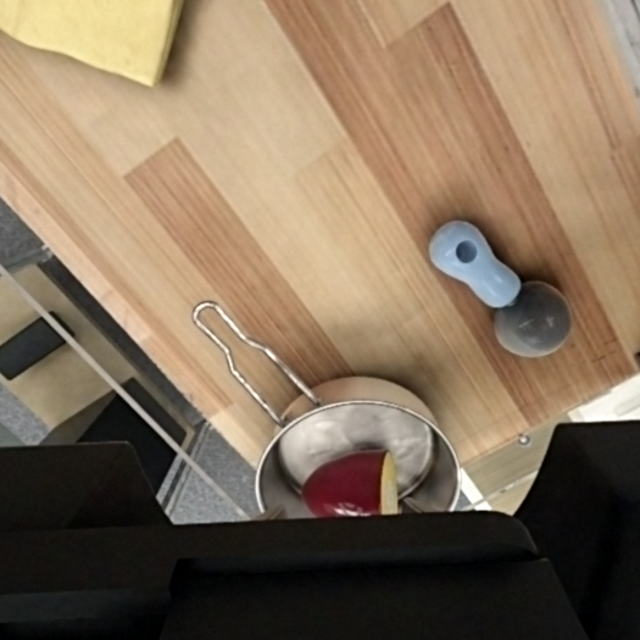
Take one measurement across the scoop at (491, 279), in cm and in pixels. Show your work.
Real span ≈ 7.7 cm
Edges: (440, 228), (559, 347)
Apparent span = sqrt((559 - 440)^2 + (347 - 228)^2) = 168 px
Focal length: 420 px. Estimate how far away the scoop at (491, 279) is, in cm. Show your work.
Depth = focal length * real span / apparent span = 420 * 7.7 / 168 = 19.2 cm
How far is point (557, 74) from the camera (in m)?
0.172
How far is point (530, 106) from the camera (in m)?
0.176
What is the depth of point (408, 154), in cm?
18.0
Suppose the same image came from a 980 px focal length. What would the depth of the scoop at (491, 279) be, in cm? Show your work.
Depth = focal length * real span / apparent span = 980 * 7.7 / 168 = 44.9 cm
